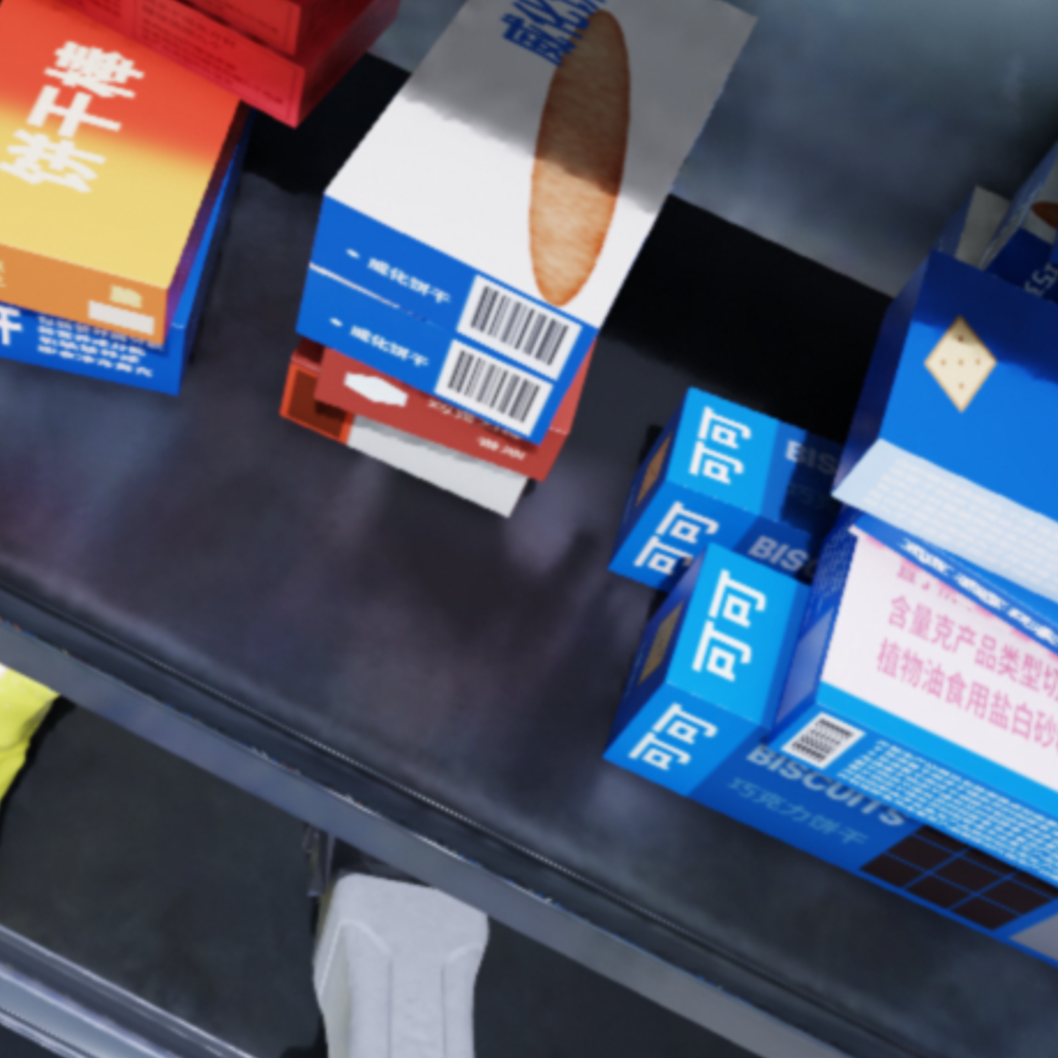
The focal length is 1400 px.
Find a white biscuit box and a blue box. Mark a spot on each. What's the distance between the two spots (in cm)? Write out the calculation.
White biscuit box: at (451, 172), depth ≈ 38.1 cm
Blue box: at (1036, 800), depth ≈ 34.4 cm
Gap in the image plane ≈ 21.6 cm
Depth gap = 38.1 - 34.4 = 3.7 cm
Total distance = √(gap in the image plane² + depth gap²) = √(21.6² + 3.7²) = 21.9 cm
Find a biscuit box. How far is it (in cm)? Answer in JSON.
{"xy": [994, 449], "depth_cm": 35.1}
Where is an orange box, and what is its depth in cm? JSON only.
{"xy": [56, 100], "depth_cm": 43.8}
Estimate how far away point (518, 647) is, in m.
0.438
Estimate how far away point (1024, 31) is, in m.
0.458
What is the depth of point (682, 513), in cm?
42.5
